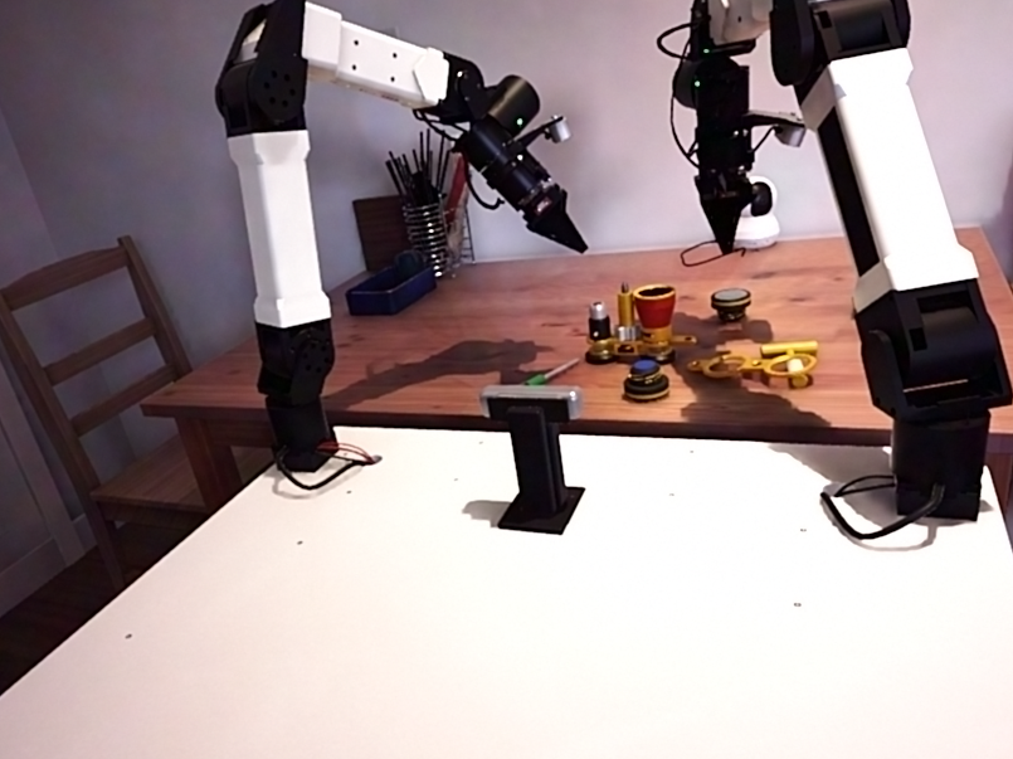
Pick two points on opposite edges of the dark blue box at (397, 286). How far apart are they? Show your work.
Physical size ≈ 19.3 cm
Opposite edges: (350, 314), (433, 267)
Apparent size = √((433 - 350)² + (314 - 267)²) = 95 px
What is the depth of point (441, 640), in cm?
56.9
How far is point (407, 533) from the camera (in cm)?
71.0
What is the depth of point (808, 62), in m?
0.615
